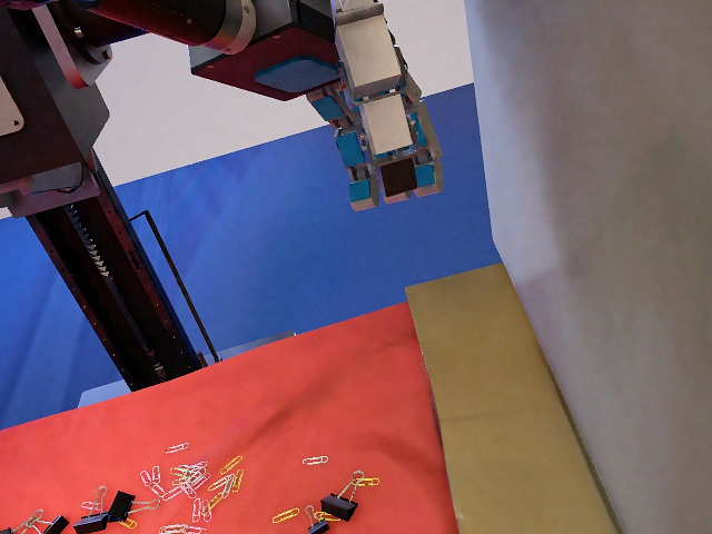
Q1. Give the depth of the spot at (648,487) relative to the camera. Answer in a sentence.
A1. As far as I can tell, the spot at (648,487) is 394 mm from the camera.

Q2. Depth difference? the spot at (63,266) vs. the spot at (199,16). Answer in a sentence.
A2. Relative to the camera, the spot at (63,266) is deeper than the spot at (199,16) by 677 mm.

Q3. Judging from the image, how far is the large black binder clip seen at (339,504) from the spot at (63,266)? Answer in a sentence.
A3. The Euclidean distance from the large black binder clip seen at (339,504) to the spot at (63,266) measures 724 mm.

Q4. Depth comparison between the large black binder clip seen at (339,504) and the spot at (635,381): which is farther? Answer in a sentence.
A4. Comparing the large black binder clip seen at (339,504) with the spot at (635,381), the object at greater depth is the large black binder clip seen at (339,504).

